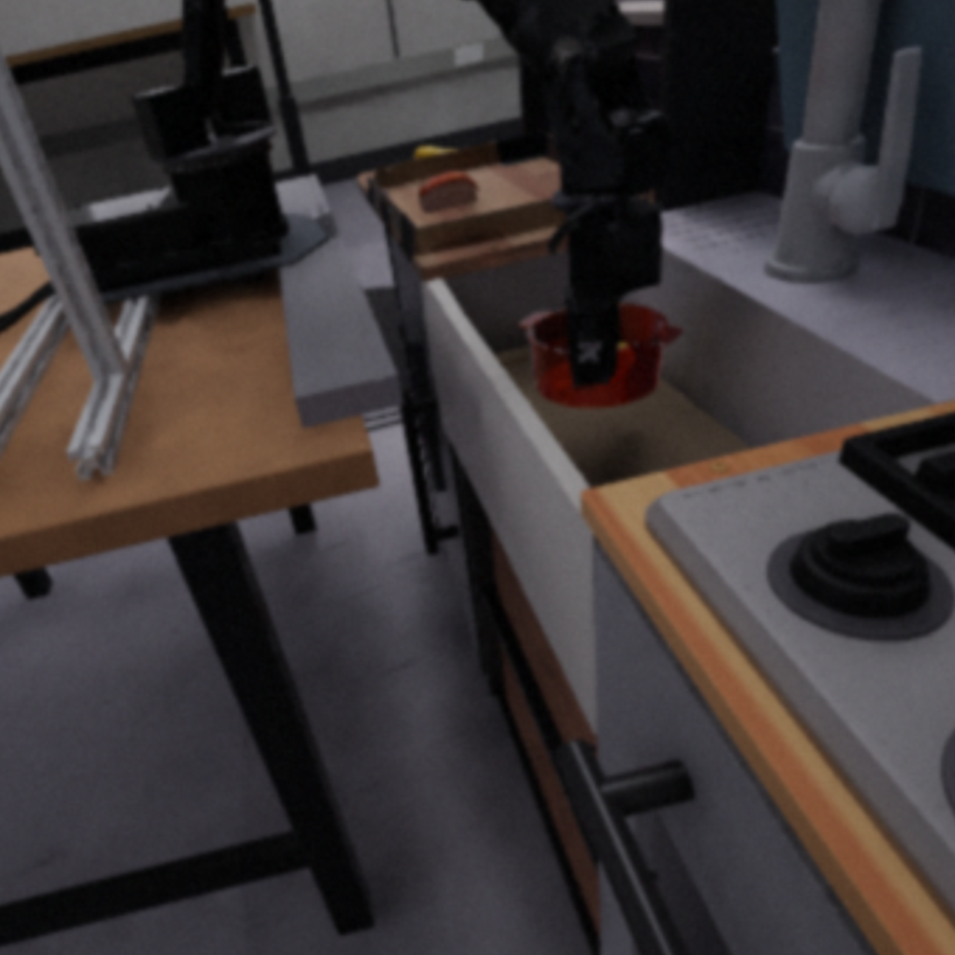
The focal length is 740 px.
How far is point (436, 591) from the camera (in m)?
1.041
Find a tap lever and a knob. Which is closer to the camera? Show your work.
Tap lever: at (860, 198), depth ≈ 38.3 cm
Knob: at (891, 582), depth ≈ 21.1 cm
Depths: 21.1 < 38.3
Closer to the camera: knob
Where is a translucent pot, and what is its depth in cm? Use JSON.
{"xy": [639, 321], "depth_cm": 48.7}
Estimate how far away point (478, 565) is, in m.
0.761
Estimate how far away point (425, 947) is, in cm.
66.4
